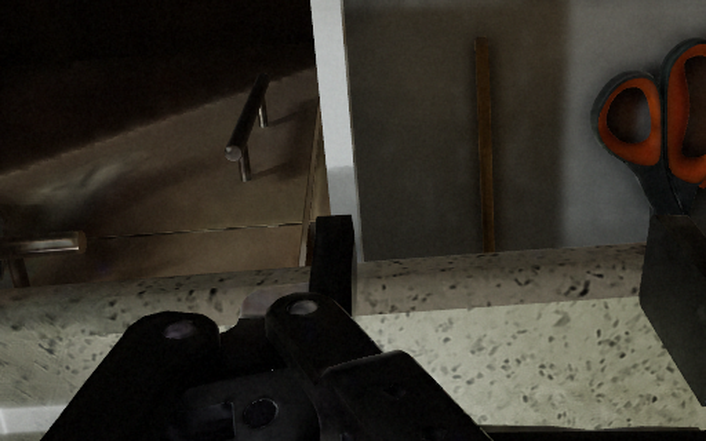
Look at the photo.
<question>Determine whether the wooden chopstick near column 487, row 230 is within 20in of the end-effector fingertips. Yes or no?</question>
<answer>yes</answer>
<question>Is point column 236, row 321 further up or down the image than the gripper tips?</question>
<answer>In the image, point column 236, row 321 appears further down.</answer>
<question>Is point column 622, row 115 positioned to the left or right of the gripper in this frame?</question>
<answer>I'd say right.</answer>
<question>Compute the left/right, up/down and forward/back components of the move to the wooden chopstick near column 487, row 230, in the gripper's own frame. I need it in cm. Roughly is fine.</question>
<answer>You'd move 4cm to the right, 11cm down and 25cm forward.</answer>
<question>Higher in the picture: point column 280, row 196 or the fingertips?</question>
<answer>In the picture, point column 280, row 196 appears higher than the fingertips.</answer>
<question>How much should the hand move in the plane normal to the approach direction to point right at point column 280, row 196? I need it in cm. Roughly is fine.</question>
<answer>In the tool frame, pointing the fingers straight at point column 280, row 196 calls for a shift of 8cm to the left and 13cm down.</answer>
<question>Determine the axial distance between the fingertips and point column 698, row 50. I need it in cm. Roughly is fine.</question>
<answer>Roughly 24cm.</answer>
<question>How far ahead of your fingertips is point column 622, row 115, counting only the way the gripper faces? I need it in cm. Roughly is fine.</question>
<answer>25cm in the pointing direction.</answer>
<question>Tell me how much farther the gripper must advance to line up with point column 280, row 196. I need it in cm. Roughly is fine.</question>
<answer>Something like 34cm.</answer>
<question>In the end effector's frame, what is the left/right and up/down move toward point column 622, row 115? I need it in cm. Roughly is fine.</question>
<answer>To center point column 622, row 115 on the tool axis, the gripper moves 11cm to the right and 5cm down.</answer>
